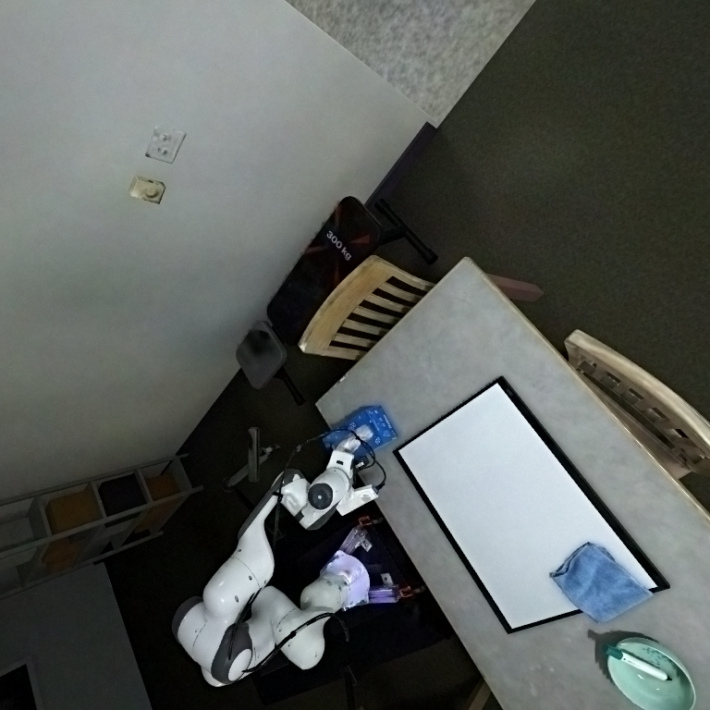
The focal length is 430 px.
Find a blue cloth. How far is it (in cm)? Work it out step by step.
Pixel: (602, 601)
Edges: (580, 609), (620, 565)
Size in the image = sqrt((620 - 580)^2 + (609 - 565)^2) = 59 px
Real size: about 14.9 cm
Depth = focal length * real size / size in the image = 430 * 14.9 / 59 = 108.6 cm
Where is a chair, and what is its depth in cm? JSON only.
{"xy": [677, 409], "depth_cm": 84.3}
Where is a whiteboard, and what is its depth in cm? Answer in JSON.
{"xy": [510, 472], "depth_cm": 116.5}
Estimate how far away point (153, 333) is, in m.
2.152
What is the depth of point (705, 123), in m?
1.422
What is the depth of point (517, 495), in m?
1.157
